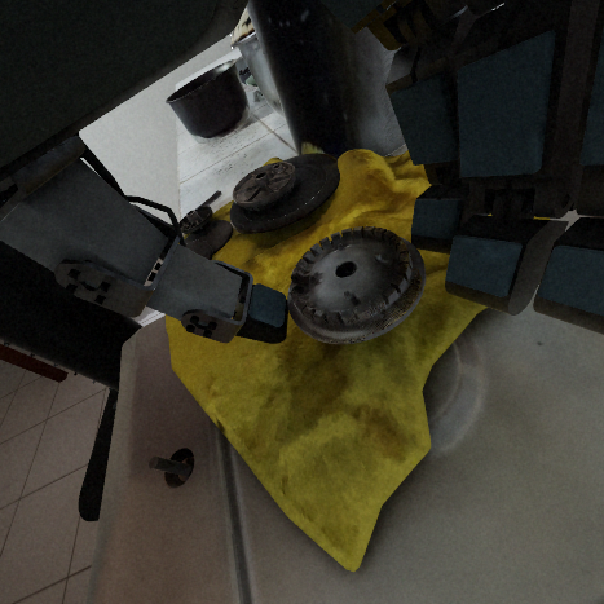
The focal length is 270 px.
Operator: How much more remote from the camera is the large black burner cap located at column 311, row 181 than the spot at pixel column 396, row 441?
Robot: 0.166 m
Operator: Is the black pot located at column 215, row 109 or is the stove knob stem located at column 175, row 466 the farther one from the camera?
Robot: The black pot
Operator: How far off is the spot at pixel column 382, row 424 from whoever took this picture?
Robot: 0.124 m
Operator: Report the depth value at the spot at pixel column 480, row 135.
Robot: 0.083 m
